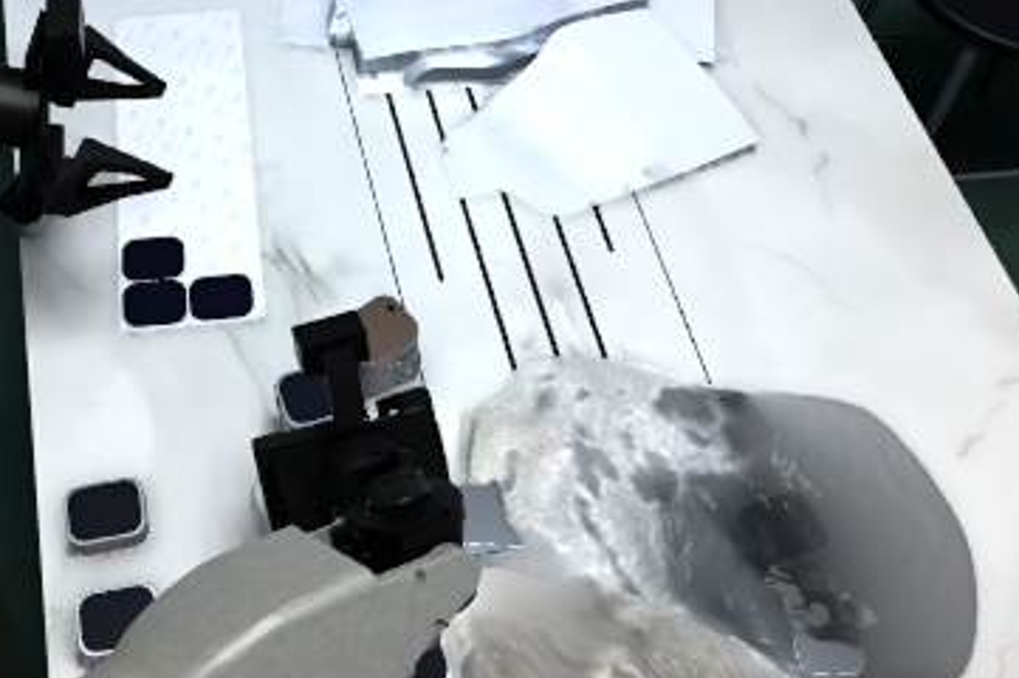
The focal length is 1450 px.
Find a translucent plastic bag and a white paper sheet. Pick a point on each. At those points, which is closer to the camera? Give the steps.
Translucent plastic bag: at (839, 521), depth: about 103.5 cm
White paper sheet: at (622, 114), depth: about 127.0 cm
Compare the depths: 103.5 < 127.0
Closer: translucent plastic bag
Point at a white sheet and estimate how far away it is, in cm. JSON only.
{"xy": [405, 15], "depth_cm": 133.4}
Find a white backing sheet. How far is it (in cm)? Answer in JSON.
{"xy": [196, 55], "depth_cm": 134.4}
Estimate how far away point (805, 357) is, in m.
1.148
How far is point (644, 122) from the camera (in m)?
1.267
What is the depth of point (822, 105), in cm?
131.0
